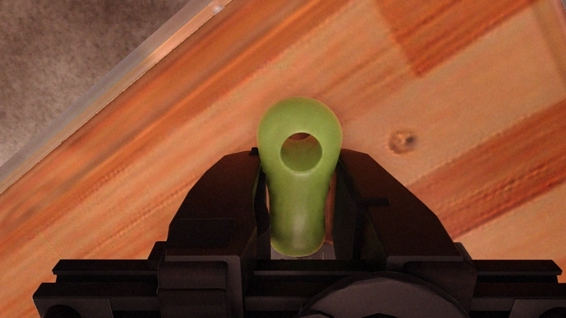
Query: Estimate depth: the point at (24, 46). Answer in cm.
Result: About 62.5 centimetres.
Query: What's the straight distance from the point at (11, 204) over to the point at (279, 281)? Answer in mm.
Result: Roughly 115 millimetres in a straight line.
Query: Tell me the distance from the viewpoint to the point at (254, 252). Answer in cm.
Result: Depth: 7.2 centimetres.
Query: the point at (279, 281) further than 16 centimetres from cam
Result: Nope
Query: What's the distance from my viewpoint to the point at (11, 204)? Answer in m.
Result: About 0.135 metres from the camera.
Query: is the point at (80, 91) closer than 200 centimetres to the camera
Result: Yep
